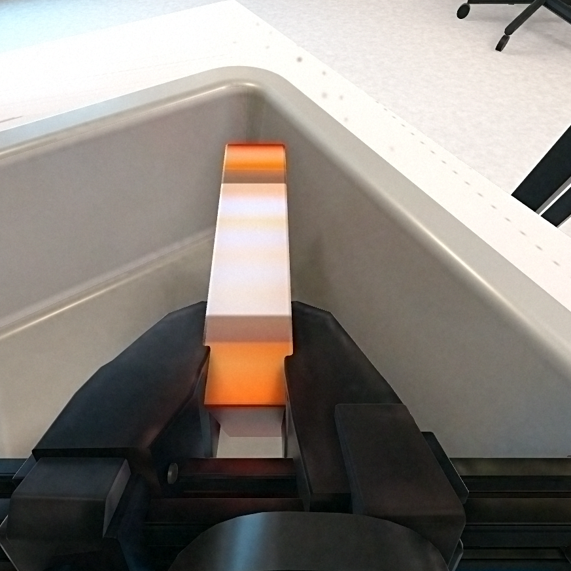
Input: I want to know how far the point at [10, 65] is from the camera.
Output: 13.3 cm
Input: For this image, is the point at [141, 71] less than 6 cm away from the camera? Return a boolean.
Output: false
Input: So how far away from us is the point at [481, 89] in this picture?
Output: 131.9 cm
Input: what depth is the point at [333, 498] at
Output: 3.4 cm
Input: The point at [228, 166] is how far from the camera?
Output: 8.3 cm
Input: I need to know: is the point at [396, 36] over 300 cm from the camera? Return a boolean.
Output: false
